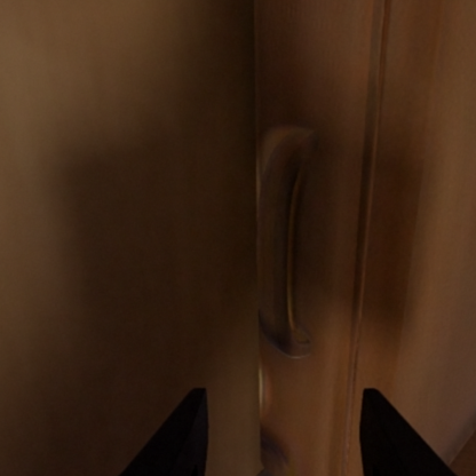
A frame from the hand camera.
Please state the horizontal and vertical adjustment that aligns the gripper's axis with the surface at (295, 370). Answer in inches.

right 0.2 in, down 2.3 in

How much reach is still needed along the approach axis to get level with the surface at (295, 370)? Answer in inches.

approx. 3.0 in

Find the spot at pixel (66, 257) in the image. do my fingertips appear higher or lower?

lower

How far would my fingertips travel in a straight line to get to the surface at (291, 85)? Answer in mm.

approx. 101 mm

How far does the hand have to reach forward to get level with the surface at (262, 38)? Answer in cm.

approx. 9.3 cm

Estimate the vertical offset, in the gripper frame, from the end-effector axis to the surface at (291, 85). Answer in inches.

up 2.3 in

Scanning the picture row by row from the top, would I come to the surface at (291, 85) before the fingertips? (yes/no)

yes

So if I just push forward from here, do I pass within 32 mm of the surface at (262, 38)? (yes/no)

no

